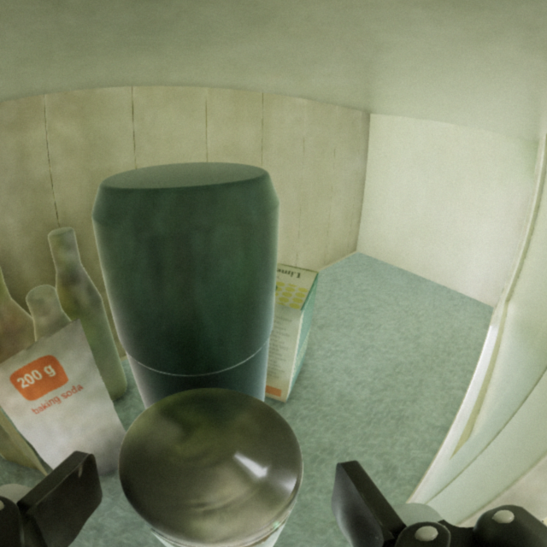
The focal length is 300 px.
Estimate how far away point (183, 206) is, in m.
0.095
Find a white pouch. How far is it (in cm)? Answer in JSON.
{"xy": [65, 380], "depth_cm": 14.2}
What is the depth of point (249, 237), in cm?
10.8
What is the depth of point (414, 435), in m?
0.213
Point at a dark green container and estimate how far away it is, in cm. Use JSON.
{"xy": [215, 315], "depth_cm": 11.3}
